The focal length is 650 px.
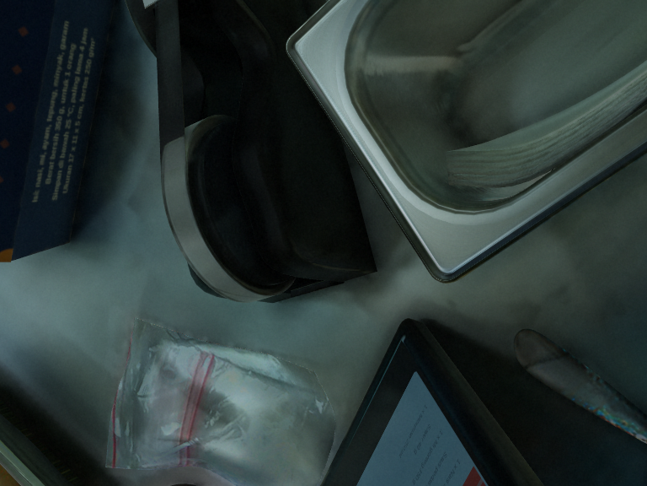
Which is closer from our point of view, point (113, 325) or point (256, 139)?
point (256, 139)

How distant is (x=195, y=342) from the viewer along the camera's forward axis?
1.243ft

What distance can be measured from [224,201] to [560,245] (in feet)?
0.482

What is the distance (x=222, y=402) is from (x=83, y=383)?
0.378 feet

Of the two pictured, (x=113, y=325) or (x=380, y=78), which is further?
(x=113, y=325)

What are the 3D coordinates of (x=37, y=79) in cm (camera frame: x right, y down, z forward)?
(-15.3, -8.7, 35.8)

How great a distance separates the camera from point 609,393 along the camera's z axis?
0.898 feet

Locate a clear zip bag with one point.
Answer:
(252, 412)

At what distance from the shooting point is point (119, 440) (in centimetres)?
40.9

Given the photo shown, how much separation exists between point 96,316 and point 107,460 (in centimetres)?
9.0

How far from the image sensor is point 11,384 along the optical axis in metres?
0.454

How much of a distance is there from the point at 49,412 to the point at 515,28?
1.210ft

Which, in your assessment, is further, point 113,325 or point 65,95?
point 113,325

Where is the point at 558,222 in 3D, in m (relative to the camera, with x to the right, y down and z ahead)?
(0.104, -0.009, 0.284)

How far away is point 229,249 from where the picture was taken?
0.260 meters

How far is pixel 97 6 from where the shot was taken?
1.254 ft

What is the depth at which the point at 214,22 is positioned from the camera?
0.303 m

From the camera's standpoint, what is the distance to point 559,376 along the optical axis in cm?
28.1
